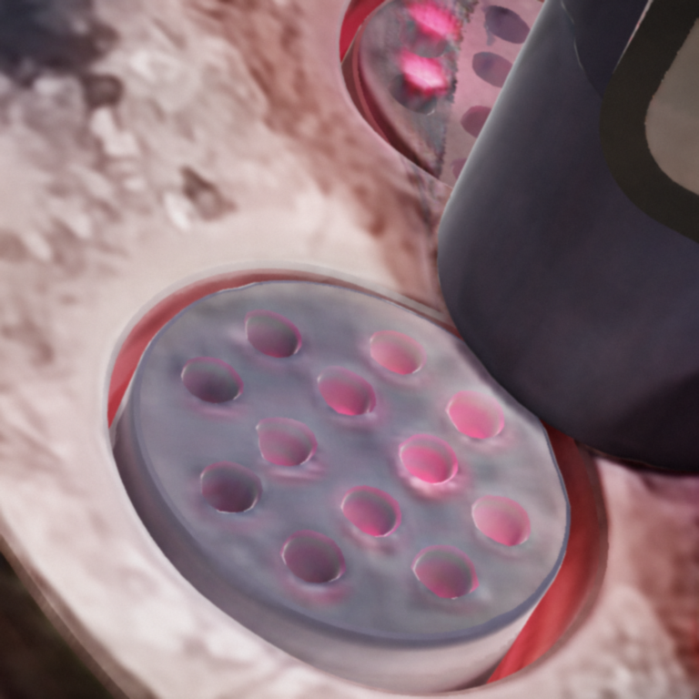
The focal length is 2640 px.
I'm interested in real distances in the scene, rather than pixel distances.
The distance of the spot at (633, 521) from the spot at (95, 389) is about 12.3 centimetres.
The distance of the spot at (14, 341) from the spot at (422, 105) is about 16.6 centimetres.
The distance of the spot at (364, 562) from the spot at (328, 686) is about 3.3 centimetres.
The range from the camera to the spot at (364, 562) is 54.3 centimetres.
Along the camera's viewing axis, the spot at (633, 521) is 58.2 centimetres out.
